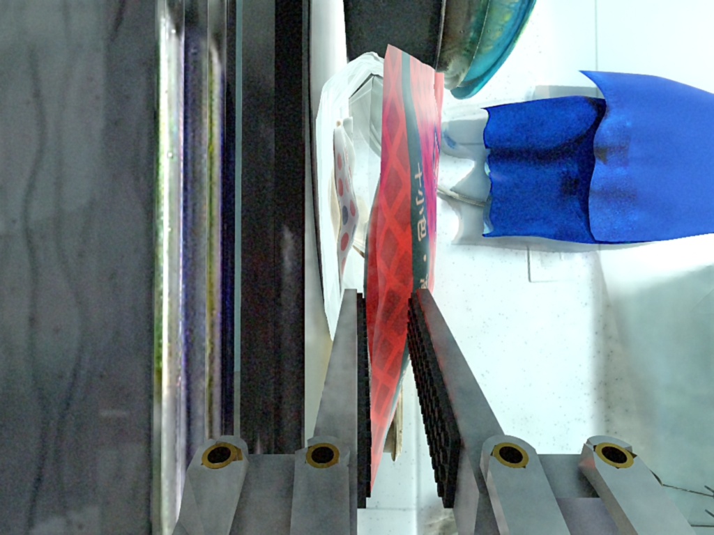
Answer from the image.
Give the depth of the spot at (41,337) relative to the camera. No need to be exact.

25 centimeters.

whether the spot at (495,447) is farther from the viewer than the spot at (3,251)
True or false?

False.

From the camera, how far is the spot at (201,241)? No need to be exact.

25 centimeters.

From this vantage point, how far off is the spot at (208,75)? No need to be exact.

25 centimeters.

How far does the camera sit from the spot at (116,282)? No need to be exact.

25 centimeters.

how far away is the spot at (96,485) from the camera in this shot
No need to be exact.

25 centimeters.

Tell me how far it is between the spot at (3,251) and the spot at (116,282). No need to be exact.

7 centimeters.

